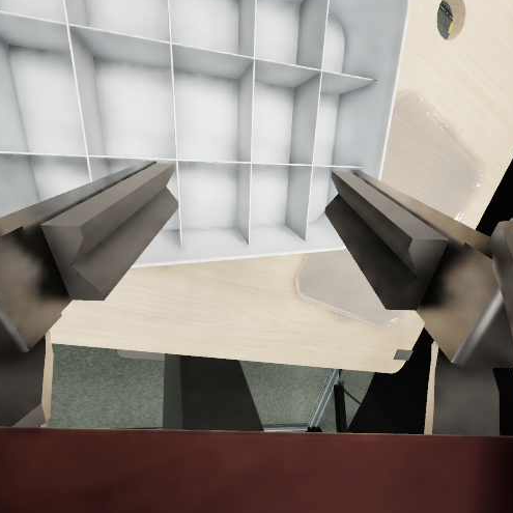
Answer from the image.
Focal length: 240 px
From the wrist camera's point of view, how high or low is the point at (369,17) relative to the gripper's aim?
0.107 meters up
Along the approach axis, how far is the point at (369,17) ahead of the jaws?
0.182 meters
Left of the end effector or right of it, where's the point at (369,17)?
Right
